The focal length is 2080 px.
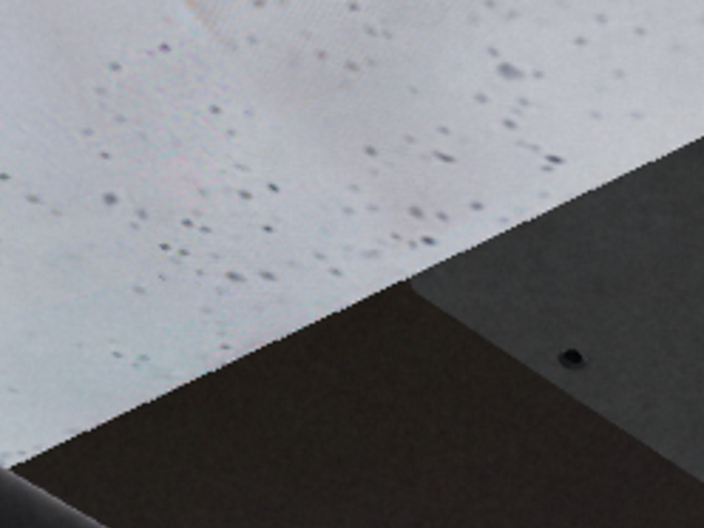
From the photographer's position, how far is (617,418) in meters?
0.700

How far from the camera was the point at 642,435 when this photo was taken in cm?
70.2

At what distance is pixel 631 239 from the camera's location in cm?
64.0

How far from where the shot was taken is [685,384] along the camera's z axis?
0.678 m

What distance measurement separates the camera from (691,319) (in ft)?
2.153

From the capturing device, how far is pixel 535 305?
673mm

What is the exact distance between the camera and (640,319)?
2.175 ft

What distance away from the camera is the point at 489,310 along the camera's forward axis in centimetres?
68.1
